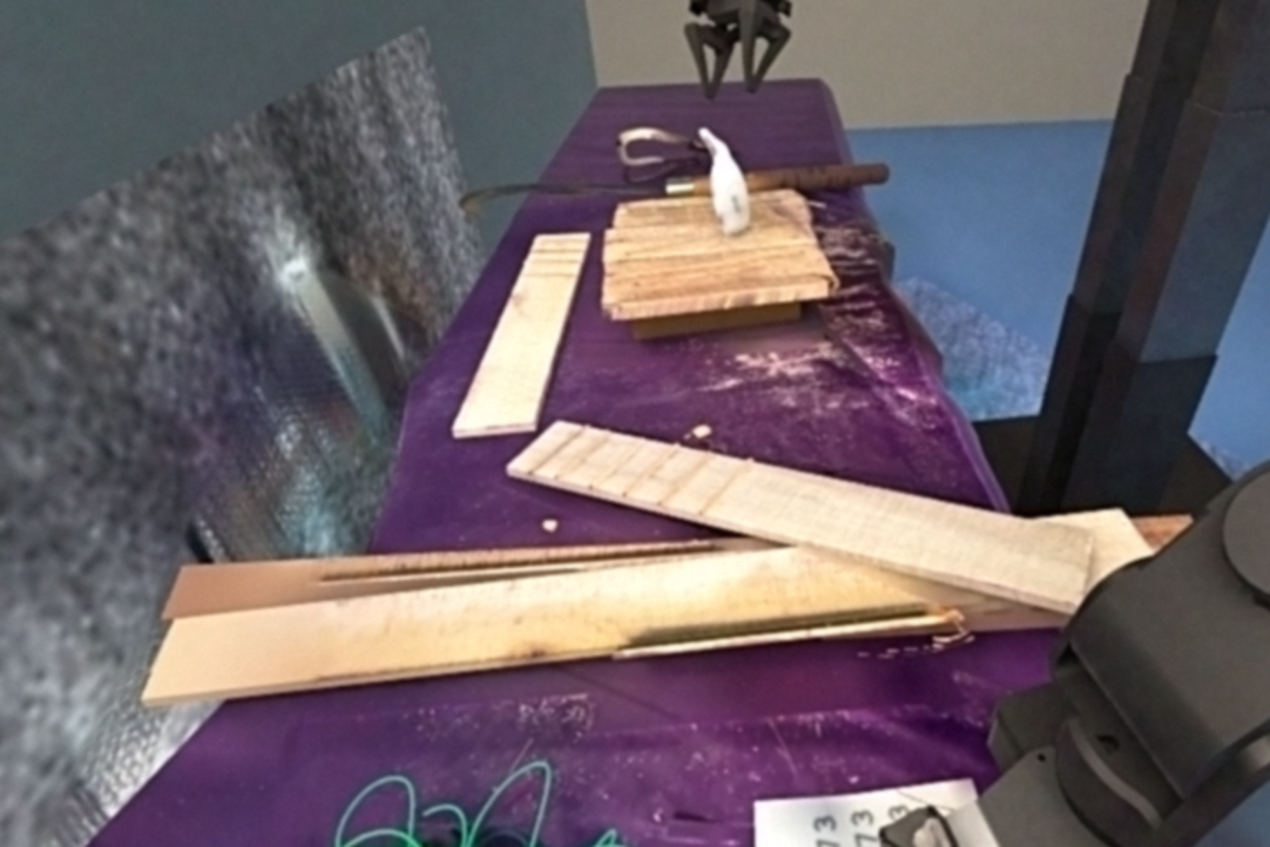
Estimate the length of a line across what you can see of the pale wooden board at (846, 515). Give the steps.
Physical span ≈ 43.6 cm
Edges: (536, 439), (1086, 575)
Apparent span = √((1086 − 536)² + (575 − 439)²) = 567 px
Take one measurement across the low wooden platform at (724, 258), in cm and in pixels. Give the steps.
Physical span ≈ 22.9 cm
Edges: (604, 274), (820, 247)
Apparent span = √((820 − 604)² + (274 − 247)²) = 218 px
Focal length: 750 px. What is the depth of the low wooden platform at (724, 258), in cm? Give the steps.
Distance = focal length × physical span ÷ apparent span = 750 × 22.9 ÷ 218 = 78.8 cm
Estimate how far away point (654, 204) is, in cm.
90.2
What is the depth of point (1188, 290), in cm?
66.8
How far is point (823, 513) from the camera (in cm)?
53.2
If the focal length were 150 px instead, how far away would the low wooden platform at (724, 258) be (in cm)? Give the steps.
Distance = focal length × physical span ÷ apparent span = 150 × 22.9 ÷ 218 = 15.8 cm
